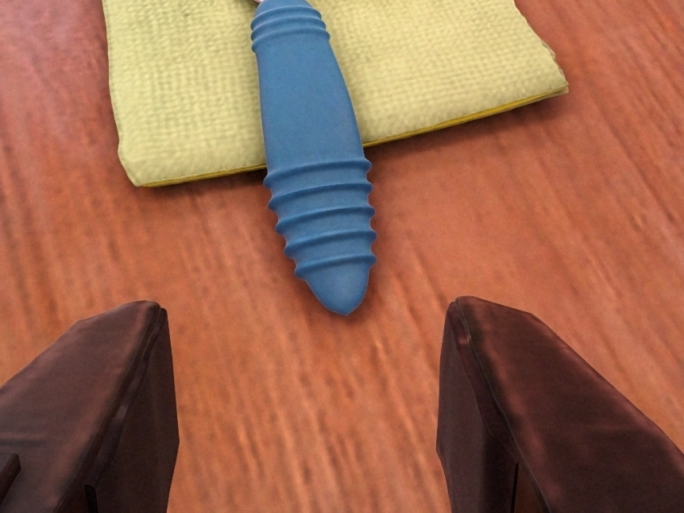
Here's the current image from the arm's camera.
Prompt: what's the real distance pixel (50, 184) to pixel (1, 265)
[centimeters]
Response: 2.3cm

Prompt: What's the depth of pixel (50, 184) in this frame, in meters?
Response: 0.186m

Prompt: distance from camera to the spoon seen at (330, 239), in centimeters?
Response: 16.0cm

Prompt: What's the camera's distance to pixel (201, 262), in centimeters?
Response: 17.6cm

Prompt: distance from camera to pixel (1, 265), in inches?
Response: 6.9in

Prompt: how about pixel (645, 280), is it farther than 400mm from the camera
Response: no

